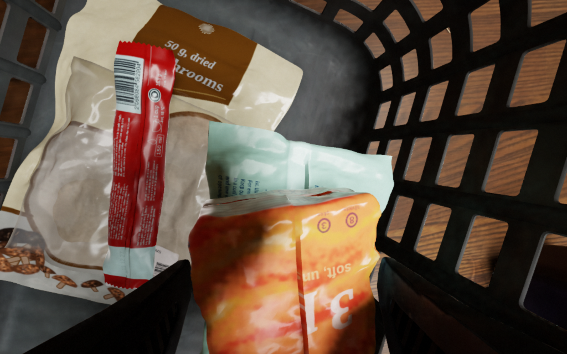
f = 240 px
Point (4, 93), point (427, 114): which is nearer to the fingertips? point (4, 93)
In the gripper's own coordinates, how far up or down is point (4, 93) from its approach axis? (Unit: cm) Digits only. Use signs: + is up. 6.5
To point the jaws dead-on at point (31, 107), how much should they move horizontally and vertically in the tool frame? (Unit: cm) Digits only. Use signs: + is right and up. -15.9, 5.6
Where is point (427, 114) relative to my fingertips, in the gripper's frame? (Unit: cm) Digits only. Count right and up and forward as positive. 15.3, 4.0, 17.3
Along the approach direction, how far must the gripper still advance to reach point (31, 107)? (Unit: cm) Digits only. 8.8
